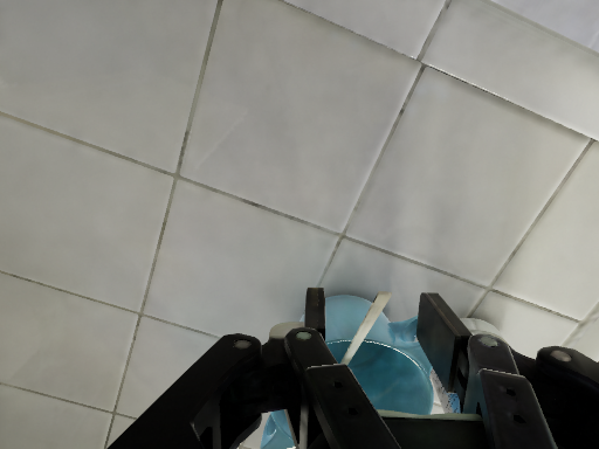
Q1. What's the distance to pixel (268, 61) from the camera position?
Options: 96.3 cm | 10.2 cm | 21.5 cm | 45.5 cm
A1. 21.5 cm

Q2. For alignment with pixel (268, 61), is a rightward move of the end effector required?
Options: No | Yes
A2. No

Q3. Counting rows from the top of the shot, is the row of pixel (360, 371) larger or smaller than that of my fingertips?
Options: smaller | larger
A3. larger

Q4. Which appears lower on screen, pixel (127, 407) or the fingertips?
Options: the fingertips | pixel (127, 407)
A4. pixel (127, 407)

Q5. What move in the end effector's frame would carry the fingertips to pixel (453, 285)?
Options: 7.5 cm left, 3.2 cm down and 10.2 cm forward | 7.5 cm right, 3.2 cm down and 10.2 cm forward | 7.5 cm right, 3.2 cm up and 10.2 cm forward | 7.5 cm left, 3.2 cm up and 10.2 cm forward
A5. 7.5 cm right, 3.2 cm down and 10.2 cm forward

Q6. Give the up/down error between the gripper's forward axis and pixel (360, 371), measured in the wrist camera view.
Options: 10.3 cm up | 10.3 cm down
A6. 10.3 cm down

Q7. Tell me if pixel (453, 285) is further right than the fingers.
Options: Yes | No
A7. Yes

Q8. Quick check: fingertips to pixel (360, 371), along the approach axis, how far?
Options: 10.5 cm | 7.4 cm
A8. 10.5 cm

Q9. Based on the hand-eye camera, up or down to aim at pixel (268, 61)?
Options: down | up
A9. up

